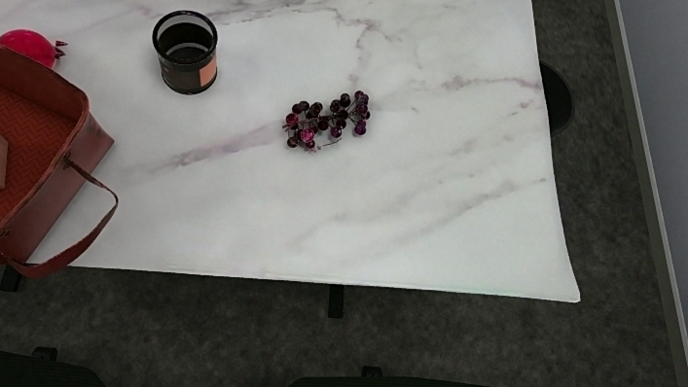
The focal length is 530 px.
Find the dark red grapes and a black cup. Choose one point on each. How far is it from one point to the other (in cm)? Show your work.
Dark red grapes: pixel (295, 122), depth ≈ 79.0 cm
Black cup: pixel (179, 33), depth ≈ 80.7 cm
Gap across the image ≈ 22.3 cm
Depth gap = 80.7 − 79.0 = 1.7 cm
Straight-line distance = √(gap across the image² + depth gap²) = √(22.3² + 1.7²) = 22.4 cm
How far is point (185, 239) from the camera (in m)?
0.732
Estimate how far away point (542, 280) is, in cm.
79.6
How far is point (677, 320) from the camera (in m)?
1.526
